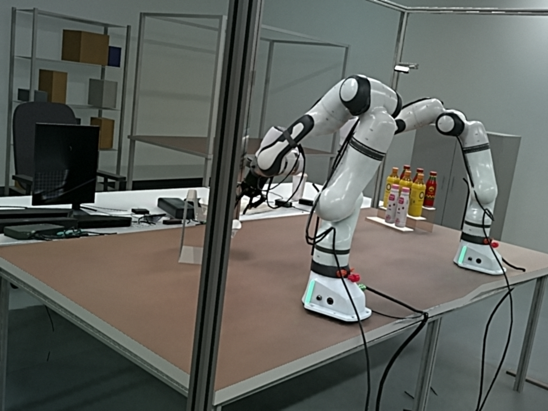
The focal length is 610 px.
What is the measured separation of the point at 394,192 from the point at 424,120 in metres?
0.665

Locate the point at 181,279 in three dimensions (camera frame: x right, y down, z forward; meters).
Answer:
(-0.311, 0.250, 2.073)

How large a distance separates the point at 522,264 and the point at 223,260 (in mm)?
2057

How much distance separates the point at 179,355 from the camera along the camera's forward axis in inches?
59.70

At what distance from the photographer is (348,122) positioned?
9.398 ft

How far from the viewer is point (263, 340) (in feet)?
5.469

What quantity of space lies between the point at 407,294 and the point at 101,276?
1068 mm

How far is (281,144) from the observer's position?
6.549ft

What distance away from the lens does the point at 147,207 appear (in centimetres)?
309.4

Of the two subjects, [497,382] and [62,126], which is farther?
[497,382]

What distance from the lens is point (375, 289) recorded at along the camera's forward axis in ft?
7.331

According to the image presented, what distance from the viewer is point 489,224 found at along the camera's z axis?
266.9 centimetres

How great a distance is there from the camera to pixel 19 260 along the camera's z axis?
206.5 centimetres

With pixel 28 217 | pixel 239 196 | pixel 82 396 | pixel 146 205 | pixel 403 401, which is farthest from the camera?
pixel 146 205

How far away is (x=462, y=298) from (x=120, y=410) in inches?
57.27

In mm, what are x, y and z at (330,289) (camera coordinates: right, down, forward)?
(172, 257, 1875)

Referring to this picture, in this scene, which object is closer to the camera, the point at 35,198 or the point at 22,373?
the point at 35,198
